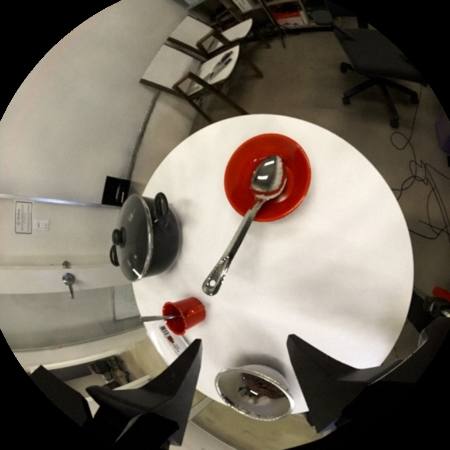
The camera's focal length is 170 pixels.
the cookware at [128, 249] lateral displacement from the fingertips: Left 26 centimetres
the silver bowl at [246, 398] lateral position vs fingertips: Right 4 centimetres
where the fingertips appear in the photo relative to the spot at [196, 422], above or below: Above
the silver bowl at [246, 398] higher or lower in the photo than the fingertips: Lower
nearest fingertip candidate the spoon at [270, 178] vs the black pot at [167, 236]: The spoon
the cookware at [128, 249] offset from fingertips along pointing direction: 29 centimetres
